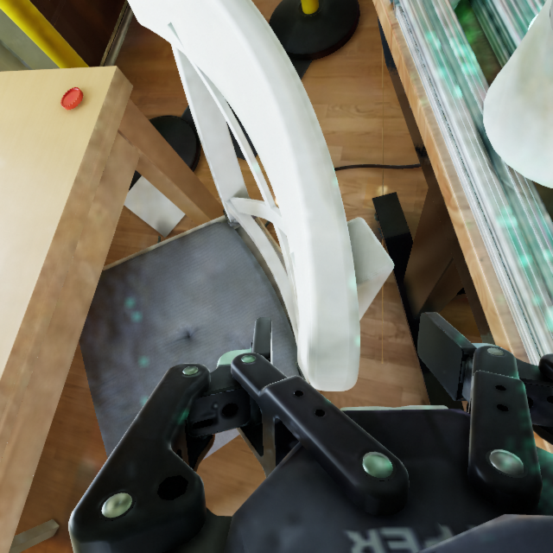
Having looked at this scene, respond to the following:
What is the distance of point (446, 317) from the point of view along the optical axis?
973mm

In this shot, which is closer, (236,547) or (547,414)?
(236,547)

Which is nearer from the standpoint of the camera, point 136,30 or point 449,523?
point 449,523

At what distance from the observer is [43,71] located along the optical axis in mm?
509

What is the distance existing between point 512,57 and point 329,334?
270mm

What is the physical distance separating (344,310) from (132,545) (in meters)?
0.102

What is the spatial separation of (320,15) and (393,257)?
1003 mm

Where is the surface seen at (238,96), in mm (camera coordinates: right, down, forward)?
(-29, -139, 272)

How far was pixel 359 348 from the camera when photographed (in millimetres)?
140

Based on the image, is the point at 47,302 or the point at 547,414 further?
the point at 47,302

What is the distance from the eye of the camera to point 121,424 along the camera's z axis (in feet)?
1.990

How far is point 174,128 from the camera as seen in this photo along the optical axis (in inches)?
53.00

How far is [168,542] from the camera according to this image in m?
0.065

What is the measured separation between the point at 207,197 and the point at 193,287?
0.721ft

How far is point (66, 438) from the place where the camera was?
45.68 inches

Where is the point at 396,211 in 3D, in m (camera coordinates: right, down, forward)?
(0.322, -0.175, 0.948)

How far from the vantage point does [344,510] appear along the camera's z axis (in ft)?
0.216
